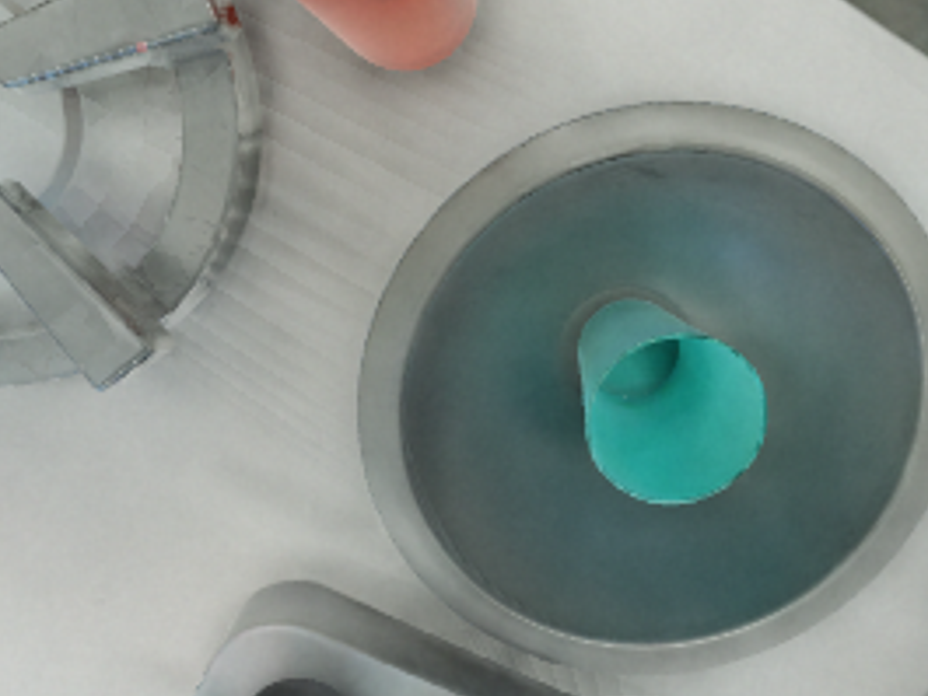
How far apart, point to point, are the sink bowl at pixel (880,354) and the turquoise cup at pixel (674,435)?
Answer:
0.066 metres
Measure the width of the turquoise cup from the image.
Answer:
0.049 metres
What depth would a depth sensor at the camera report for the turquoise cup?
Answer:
0.203 metres
